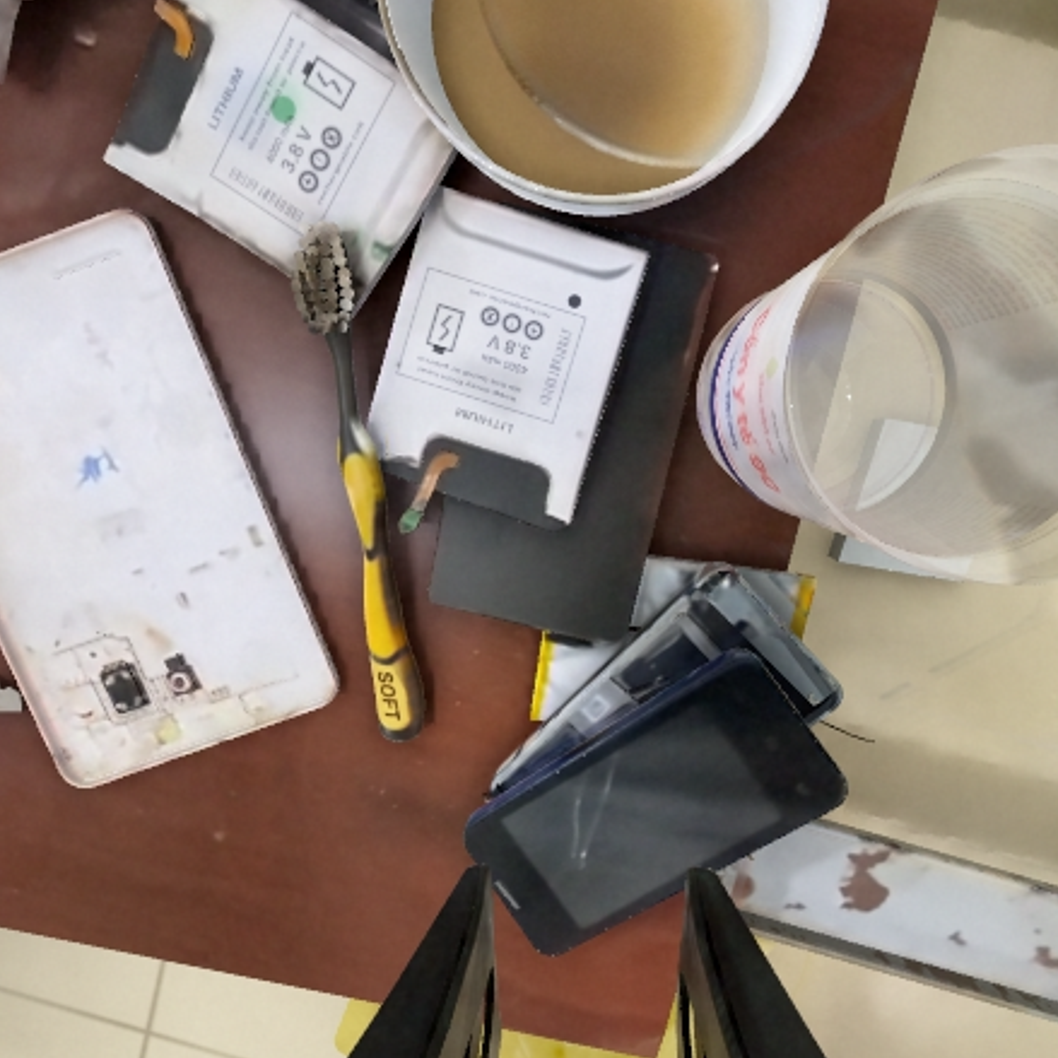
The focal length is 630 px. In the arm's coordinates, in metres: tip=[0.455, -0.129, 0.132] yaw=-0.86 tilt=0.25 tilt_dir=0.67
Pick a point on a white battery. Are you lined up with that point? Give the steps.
White battery: at (500, 415)
Spot straight below the gripper: (582, 637)
Gap right in the picture: about -0.028 m
Gap up in the picture: about 0.077 m
Picture right, in the arm's axes = (cos(yaw), sin(yaw)) = (cos(-0.86), sin(-0.86)) = (0.652, -0.758)
Picture up, in the arm's axes = (-sin(yaw), cos(yaw)) = (0.758, 0.652)
Move = gap right * picture right + gap up * picture up = -0.028 * (0.652, -0.758) + 0.077 * (0.758, 0.652) = (0.040, 0.071) m
Goal = tip + move = (0.455, -0.129) + (0.040, 0.071) = (0.495, -0.058) m
Distance to move = sqrt(0.040^2 + 0.071^2) = 0.081 m
Lined up (within 0.02 m)? 0.081 >= 0.02, so no
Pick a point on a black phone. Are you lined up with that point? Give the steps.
Black phone: at (545, 861)
Spot straight below the gripper: (582, 637)
Gap right in the picture: about -0.012 m
Gap up in the picture: about -0.071 m
Picture right, in the arm's axes = (cos(yaw), sin(yaw)) = (cos(-0.86), sin(-0.86)) = (0.652, -0.758)
Picture up, in the arm's axes = (-sin(yaw), cos(yaw)) = (0.758, 0.652)
Move = gap right * picture right + gap up * picture up = -0.012 * (0.652, -0.758) + (-0.071) * (0.758, 0.652) = (-0.062, -0.037) m
Goal = tip + move = (0.455, -0.129) + (-0.062, -0.037) = (0.393, -0.166) m
Distance to move = sqrt((-0.062)^2 + (-0.037)^2) = 0.072 m
Lined up (within 0.02 m)? 0.072 >= 0.02, so no
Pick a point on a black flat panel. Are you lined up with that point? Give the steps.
Black flat panel: at (541, 582)
Spot straight below the gripper: (582, 637)
Gap right in the picture: about -0.015 m
Gap up in the picture: about 0.019 m
Picture right, in the arm's axes = (cos(yaw), sin(yaw)) = (cos(-0.86), sin(-0.86)) = (0.652, -0.758)
Picture up, in the arm's axes = (-sin(yaw), cos(yaw)) = (0.758, 0.652)
Move = gap right * picture right + gap up * picture up = -0.015 * (0.652, -0.758) + 0.019 * (0.758, 0.652) = (0.005, 0.024) m
Goal = tip + move = (0.455, -0.129) + (0.005, 0.024) = (0.460, -0.105) m
Distance to move = sqrt(0.005^2 + 0.024^2) = 0.025 m
Lined up (within 0.02 m)? 0.025 >= 0.02, so no
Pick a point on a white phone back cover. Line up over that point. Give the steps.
White phone back cover: at (75, 492)
Spot straight below the gripper: (582, 637)
Gap right in the picture: about -0.177 m
Gap up in the picture: about 0.049 m
Picture right, in the arm's axes = (cos(yaw), sin(yaw)) = (cos(-0.86), sin(-0.86)) = (0.652, -0.758)
Picture up, in the arm's axes = (-sin(yaw), cos(yaw)) = (0.758, 0.652)
Move = gap right * picture right + gap up * picture up = -0.177 * (0.652, -0.758) + 0.049 * (0.758, 0.652) = (-0.078, 0.166) m
Goal = tip + move = (0.455, -0.129) + (-0.078, 0.166) = (0.377, 0.037) m
Distance to move = sqrt((-0.078)^2 + 0.166^2) = 0.183 m
Lined up before the move (within 0.02 m)? 0.183 >= 0.02, so no
